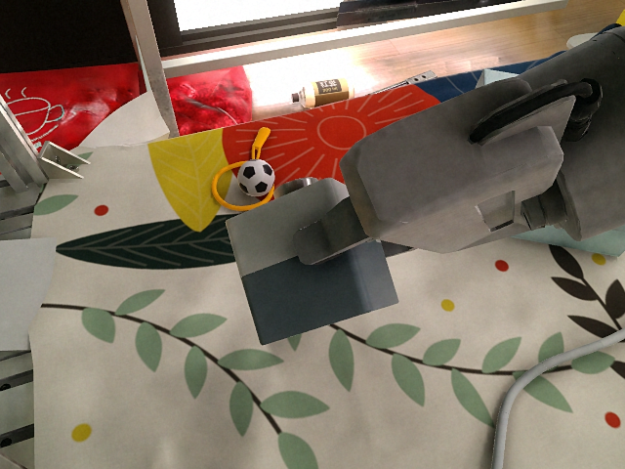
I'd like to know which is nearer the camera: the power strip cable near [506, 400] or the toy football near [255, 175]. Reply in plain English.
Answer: The power strip cable is the nearer one.
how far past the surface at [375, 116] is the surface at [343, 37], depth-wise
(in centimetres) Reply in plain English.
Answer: Roughly 114.3 centimeters.
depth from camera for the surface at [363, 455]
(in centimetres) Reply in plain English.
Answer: Depth: 32.6 centimeters.
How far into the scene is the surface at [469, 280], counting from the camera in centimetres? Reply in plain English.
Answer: Roughly 41.0 centimeters.
